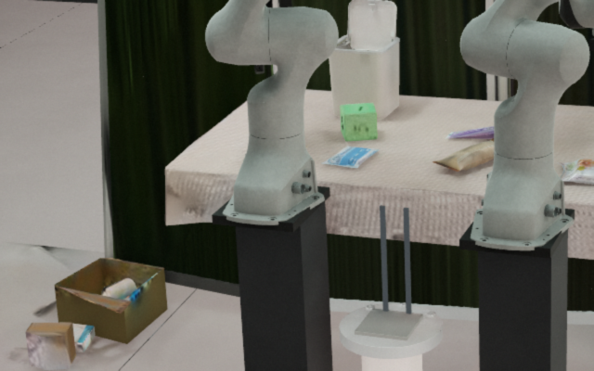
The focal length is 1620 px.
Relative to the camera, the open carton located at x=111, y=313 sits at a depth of 14.2 ft.
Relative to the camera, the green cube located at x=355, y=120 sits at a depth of 11.7 ft.
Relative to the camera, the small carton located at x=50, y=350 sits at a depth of 13.8 ft.
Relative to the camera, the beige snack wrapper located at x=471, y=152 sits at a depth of 11.1 ft.
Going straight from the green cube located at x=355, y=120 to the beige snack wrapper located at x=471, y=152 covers 1.0 ft.
